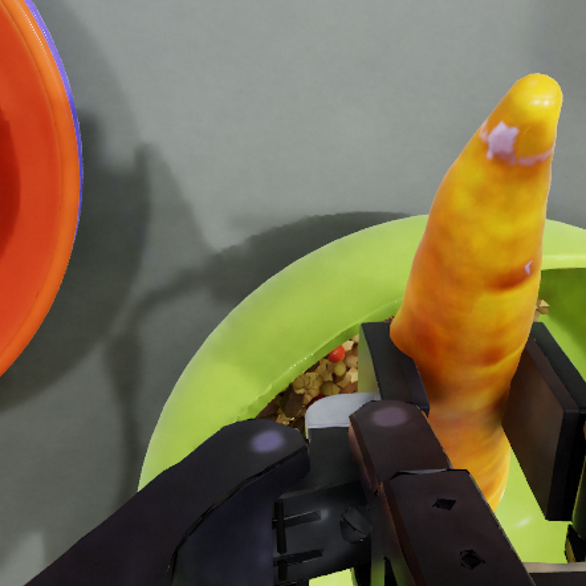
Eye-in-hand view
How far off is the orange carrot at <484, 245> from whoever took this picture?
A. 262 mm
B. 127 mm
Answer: B.
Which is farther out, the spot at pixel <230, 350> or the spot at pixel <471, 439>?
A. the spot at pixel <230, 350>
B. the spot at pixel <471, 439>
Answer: A.
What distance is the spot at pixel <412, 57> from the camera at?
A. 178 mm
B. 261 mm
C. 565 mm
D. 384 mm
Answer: B.
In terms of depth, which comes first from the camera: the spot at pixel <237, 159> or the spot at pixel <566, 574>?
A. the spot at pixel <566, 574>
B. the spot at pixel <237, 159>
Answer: A.
